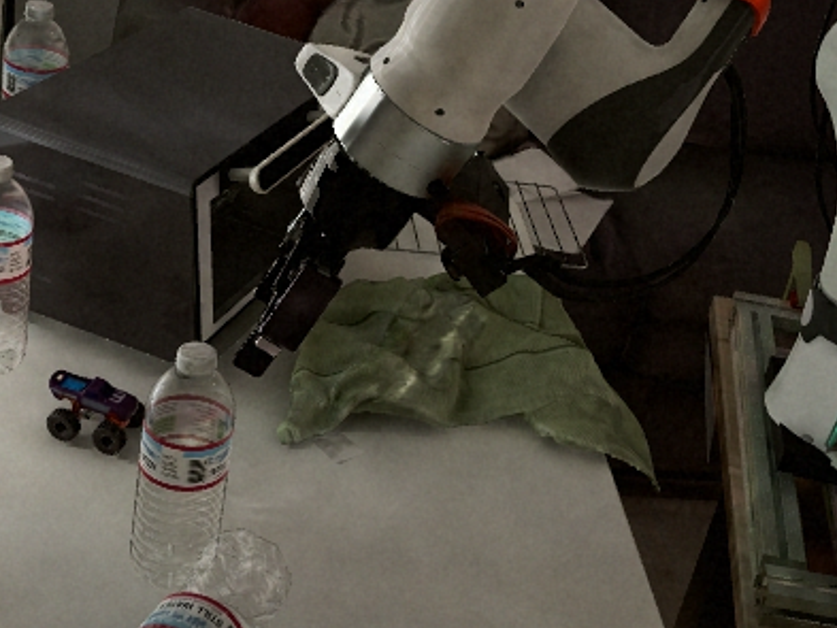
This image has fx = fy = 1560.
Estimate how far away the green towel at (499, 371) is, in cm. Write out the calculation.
Physical size: about 29.6 cm
Edge pixels: (302, 347), (611, 385)
Size in pixels = sqrt((611 - 302)^2 + (385 - 347)^2) = 311 px
Depth = focal length * physical size / size in pixels = 1560 * 29.6 / 311 = 148.5 cm
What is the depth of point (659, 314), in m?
2.387
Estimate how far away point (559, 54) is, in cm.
100.6
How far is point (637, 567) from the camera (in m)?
1.293
